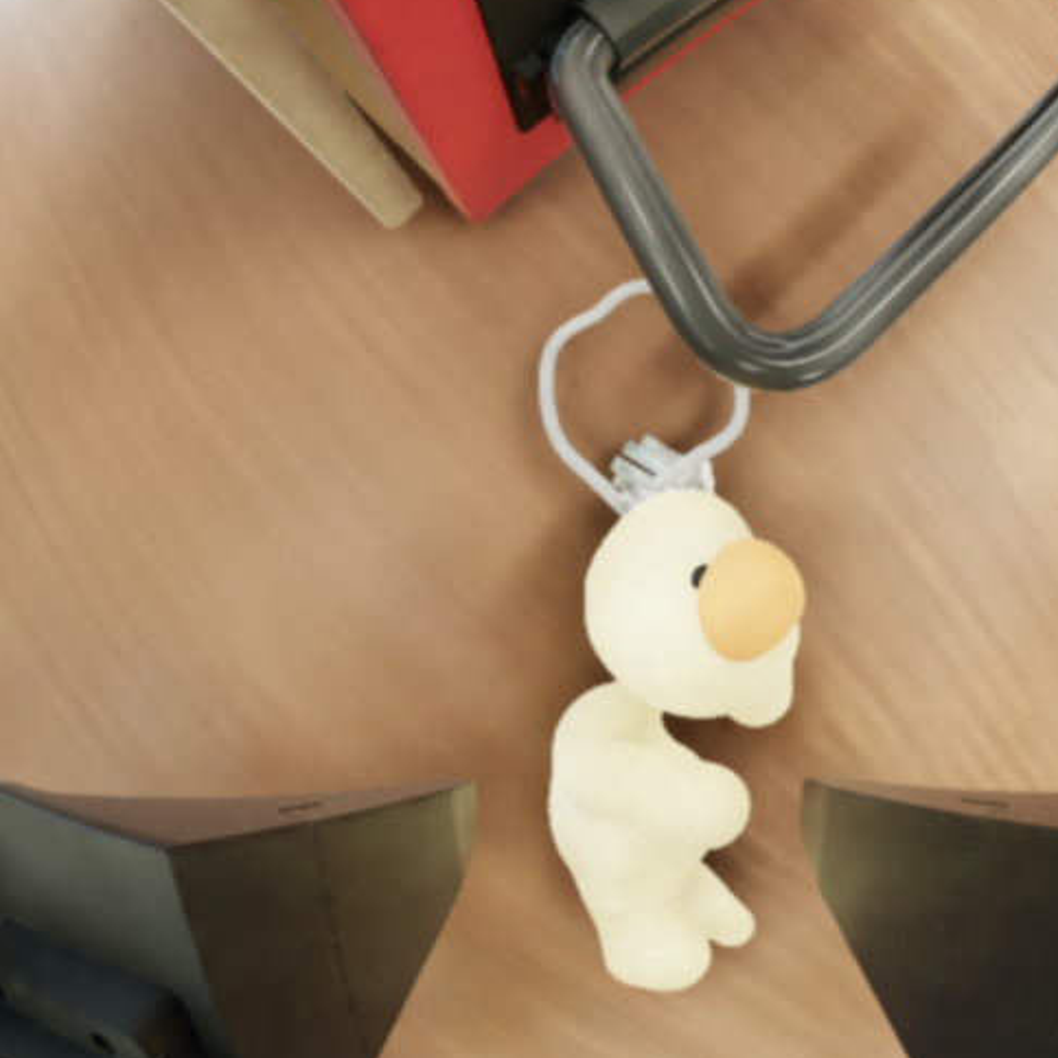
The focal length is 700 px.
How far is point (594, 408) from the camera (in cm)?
12.5
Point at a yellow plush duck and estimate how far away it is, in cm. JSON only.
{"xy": [631, 835], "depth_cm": 9.8}
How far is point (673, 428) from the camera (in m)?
0.125
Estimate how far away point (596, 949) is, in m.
0.123
